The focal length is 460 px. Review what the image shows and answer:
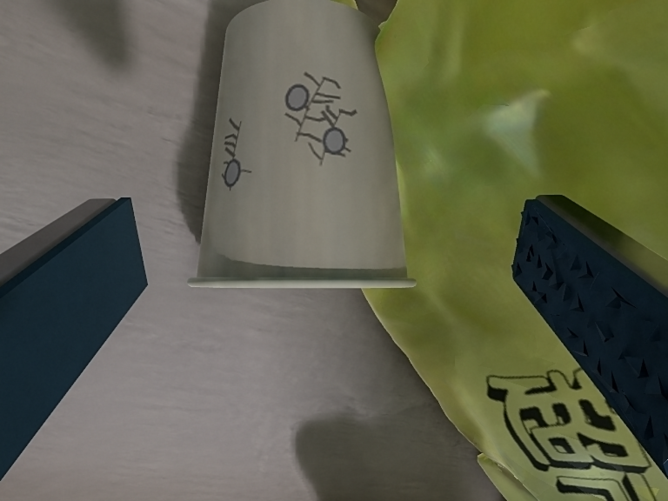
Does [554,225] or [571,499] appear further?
[571,499]

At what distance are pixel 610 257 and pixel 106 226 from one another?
8.3 cm

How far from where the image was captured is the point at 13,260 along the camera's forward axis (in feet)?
0.218

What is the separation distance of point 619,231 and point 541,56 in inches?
1.87

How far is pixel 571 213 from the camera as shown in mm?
83

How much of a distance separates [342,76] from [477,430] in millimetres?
159

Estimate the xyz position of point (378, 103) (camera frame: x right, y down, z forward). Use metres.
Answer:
(0.013, -0.044, 0.138)

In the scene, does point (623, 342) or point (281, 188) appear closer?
point (623, 342)

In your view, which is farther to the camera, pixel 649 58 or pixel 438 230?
pixel 438 230

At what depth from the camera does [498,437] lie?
0.616 ft

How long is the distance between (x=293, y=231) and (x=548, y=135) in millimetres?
71

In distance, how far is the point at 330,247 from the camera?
0.120 metres

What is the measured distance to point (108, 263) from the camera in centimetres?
8.3

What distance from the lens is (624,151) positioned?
108 mm

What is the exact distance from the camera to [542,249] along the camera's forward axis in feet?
0.281

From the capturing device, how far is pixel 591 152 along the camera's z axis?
11.5 centimetres

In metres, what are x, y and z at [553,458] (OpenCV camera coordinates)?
(0.085, 0.081, 0.178)

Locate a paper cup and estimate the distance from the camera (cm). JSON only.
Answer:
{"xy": [285, 70], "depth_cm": 12.7}
